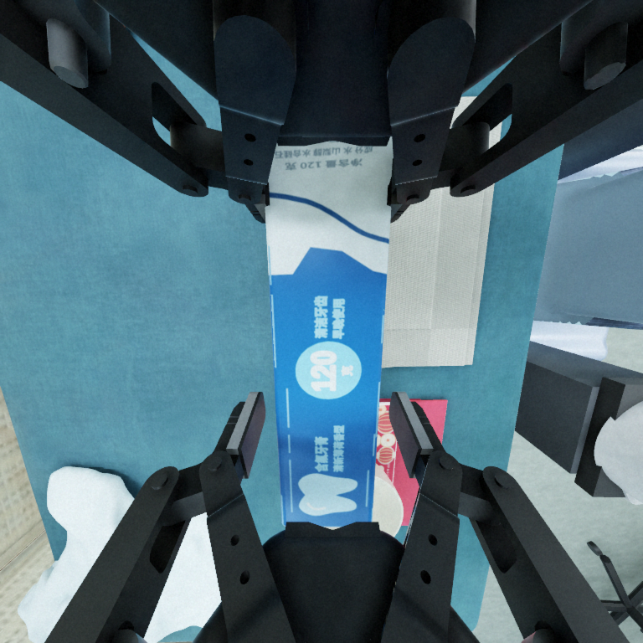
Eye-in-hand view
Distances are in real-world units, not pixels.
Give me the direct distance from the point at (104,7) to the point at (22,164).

39.0 cm

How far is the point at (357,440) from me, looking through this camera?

12.0 cm

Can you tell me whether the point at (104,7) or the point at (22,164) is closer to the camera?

the point at (104,7)

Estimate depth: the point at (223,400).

30.0 cm

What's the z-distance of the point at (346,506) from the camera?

12.9 cm

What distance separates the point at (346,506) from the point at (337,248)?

14.5 cm

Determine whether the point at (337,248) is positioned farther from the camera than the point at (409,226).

no

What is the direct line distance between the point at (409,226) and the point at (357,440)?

23.5 cm

